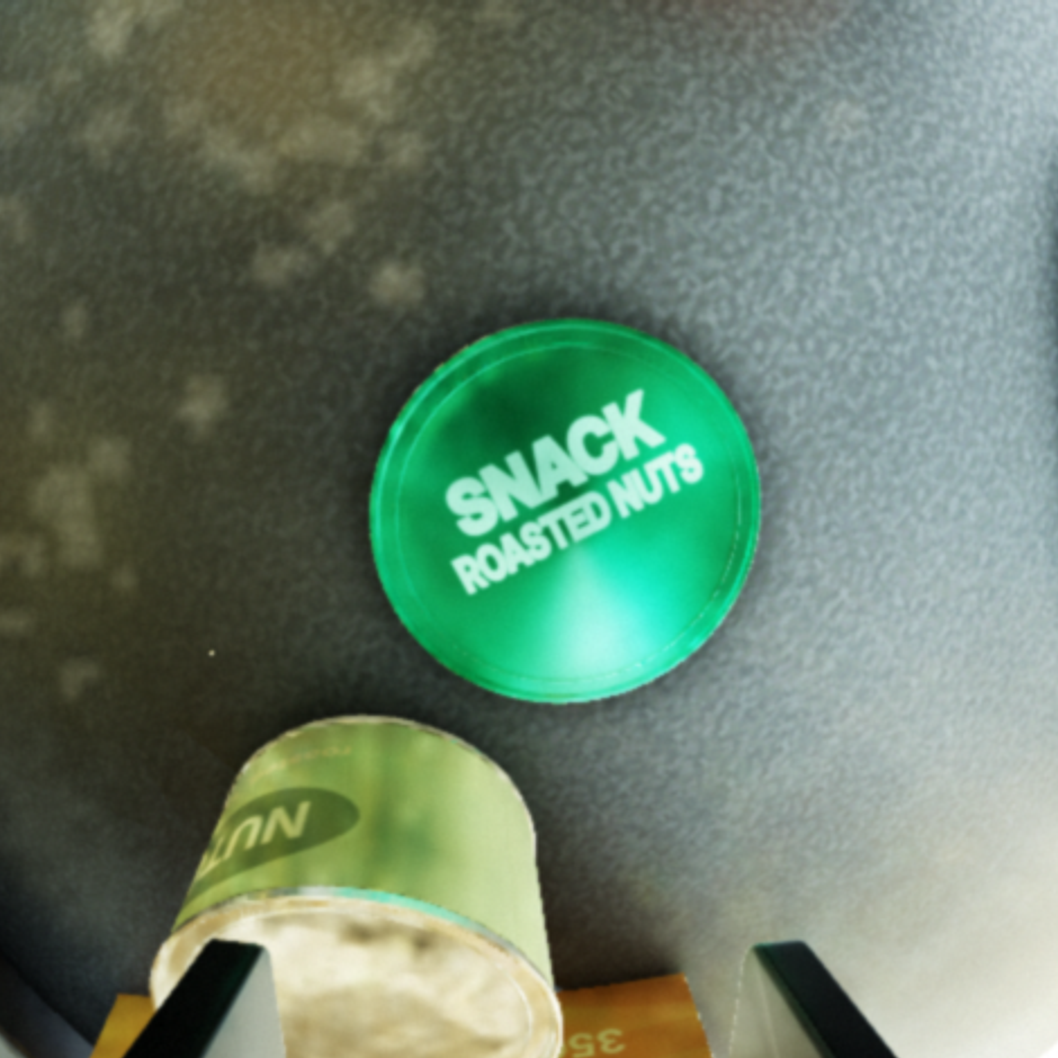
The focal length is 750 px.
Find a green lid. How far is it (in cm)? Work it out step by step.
Position in the image: (570, 557)
Edge pixels: (425, 649), (703, 371)
Size in pixels = √((703 − 425)² + (649 − 371)²) = 393 px
True size ≈ 8.6 cm
Distance = focal length × true size ÷ size in pixels = 750 × 8.6 ÷ 393 = 16.4 cm
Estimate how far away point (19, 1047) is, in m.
0.17
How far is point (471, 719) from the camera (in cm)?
17.8
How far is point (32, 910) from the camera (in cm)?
19.4
